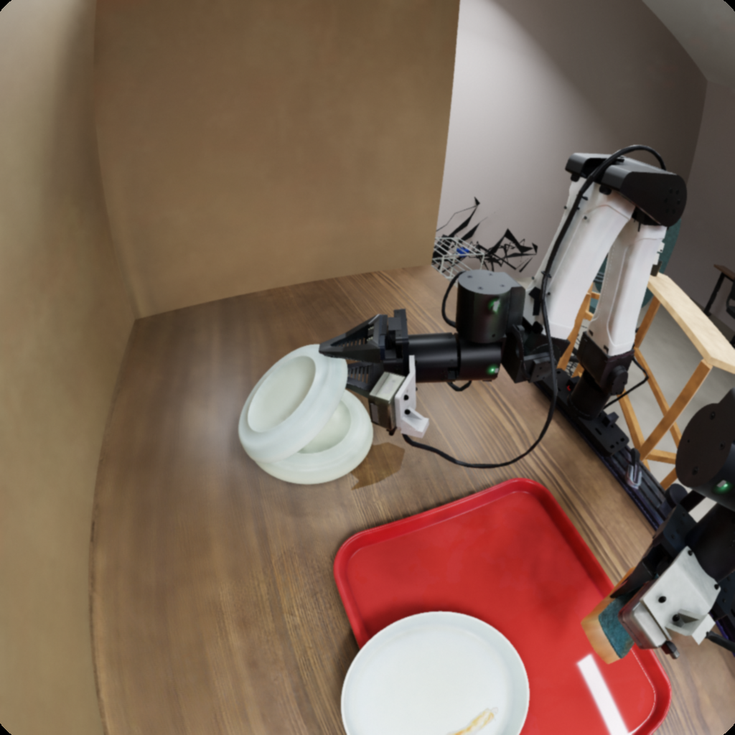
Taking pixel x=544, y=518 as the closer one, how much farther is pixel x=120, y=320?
about 7.9 inches
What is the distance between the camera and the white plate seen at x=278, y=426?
about 15.7 inches
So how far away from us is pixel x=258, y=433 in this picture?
about 16.3 inches
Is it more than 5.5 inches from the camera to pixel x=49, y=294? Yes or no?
yes
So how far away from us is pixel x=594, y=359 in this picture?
about 17.3 inches
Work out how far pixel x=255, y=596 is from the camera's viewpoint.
about 12.1 inches
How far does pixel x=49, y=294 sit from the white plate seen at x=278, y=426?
about 14.3 inches
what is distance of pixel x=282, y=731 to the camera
about 7.7 inches
